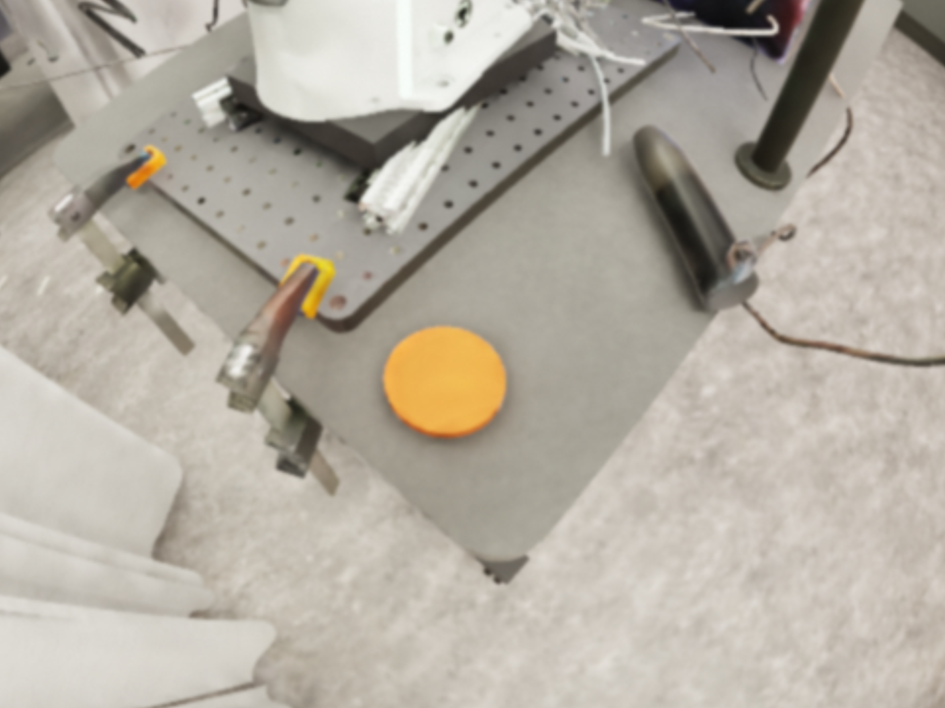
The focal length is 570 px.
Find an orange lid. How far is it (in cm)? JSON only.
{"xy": [457, 383], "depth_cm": 31.6}
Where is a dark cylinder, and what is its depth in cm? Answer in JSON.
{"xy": [716, 253], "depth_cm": 30.4}
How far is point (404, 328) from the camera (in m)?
0.339
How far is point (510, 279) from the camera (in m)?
0.347
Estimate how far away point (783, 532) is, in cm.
115.1
